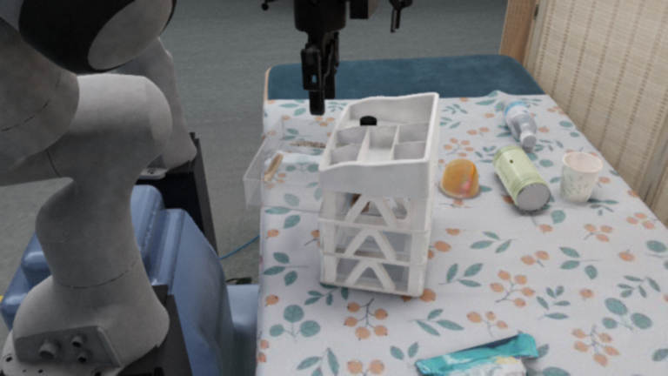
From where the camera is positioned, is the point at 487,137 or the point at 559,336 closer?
the point at 559,336

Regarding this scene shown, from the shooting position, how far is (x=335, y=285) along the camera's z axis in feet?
3.003

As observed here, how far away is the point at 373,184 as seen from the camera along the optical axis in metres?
0.792

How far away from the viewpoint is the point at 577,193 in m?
1.078

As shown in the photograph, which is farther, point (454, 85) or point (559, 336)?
point (454, 85)

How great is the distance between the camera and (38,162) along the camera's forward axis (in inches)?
24.14

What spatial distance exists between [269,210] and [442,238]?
1.052ft

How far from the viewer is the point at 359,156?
0.812m

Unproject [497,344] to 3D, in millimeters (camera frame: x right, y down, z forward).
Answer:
(226, 217, 806)

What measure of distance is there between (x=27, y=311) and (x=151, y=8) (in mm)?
578

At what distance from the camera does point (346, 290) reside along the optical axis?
2.978ft

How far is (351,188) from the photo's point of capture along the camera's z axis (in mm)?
802

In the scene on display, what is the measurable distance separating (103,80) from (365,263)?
450mm

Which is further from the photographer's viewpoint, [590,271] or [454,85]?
[454,85]

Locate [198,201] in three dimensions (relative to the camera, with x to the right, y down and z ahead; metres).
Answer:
(-0.291, 0.029, 1.248)

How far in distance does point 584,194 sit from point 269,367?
0.667 m

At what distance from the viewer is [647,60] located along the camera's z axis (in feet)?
4.520
